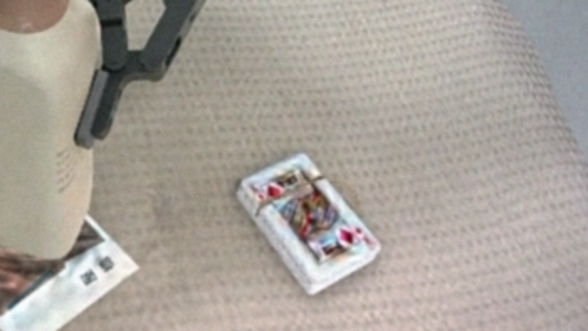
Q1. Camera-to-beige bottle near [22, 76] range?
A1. approximately 340 mm

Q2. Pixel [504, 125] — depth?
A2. approximately 661 mm

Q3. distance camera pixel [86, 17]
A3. approximately 360 mm

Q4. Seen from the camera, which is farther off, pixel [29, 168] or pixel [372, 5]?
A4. pixel [372, 5]

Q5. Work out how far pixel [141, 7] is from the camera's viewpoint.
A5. approximately 642 mm

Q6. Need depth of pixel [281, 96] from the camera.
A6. approximately 622 mm

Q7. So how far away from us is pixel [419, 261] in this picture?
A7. approximately 566 mm

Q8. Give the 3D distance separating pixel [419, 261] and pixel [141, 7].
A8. approximately 288 mm

